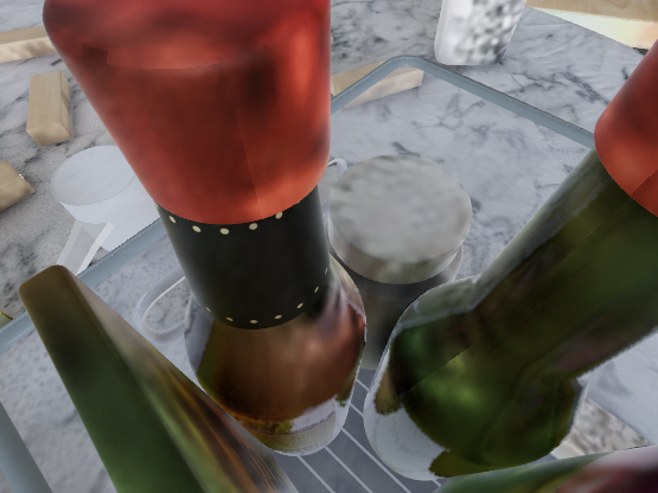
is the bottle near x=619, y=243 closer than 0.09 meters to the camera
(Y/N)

Y

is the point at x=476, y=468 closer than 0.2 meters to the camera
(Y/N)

Y

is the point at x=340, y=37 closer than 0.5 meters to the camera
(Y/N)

Y

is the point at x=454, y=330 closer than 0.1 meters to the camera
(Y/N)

Y

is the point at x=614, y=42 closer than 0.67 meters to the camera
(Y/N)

Y

